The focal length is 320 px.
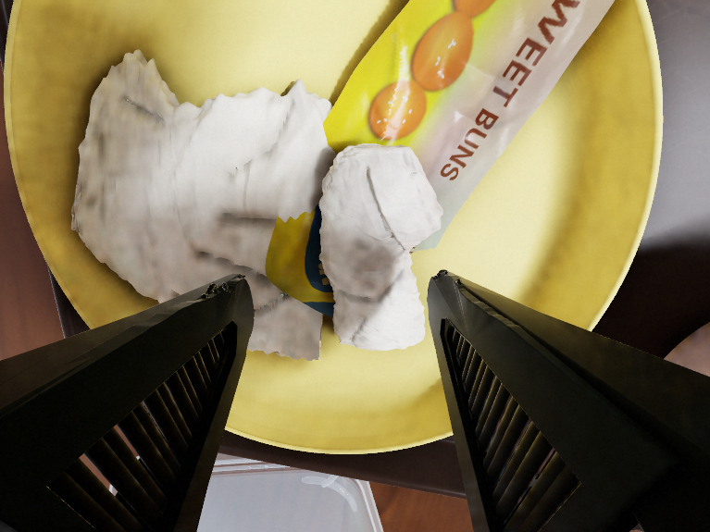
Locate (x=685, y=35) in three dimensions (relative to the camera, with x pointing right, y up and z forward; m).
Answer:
(0.092, 0.064, 0.090)

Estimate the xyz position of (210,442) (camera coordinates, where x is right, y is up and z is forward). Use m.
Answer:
(-0.029, -0.035, 0.064)

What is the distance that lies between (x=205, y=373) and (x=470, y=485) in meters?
0.06

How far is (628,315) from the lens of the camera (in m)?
0.12

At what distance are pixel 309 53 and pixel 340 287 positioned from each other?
73 millimetres

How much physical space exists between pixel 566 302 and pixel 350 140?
0.282 feet

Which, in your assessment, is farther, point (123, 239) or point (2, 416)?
point (123, 239)

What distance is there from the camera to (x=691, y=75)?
0.302 feet

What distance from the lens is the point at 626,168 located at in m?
0.09

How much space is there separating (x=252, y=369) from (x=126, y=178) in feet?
0.28

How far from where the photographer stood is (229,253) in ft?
0.37

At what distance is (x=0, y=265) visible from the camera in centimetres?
14.7

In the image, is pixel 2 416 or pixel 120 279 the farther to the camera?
pixel 120 279

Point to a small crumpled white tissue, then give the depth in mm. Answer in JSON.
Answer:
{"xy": [359, 224], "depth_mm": 95}

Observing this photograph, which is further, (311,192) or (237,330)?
(311,192)

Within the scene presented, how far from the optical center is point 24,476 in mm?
30

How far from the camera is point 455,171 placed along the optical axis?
9.8cm

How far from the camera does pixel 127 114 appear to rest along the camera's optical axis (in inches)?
3.94
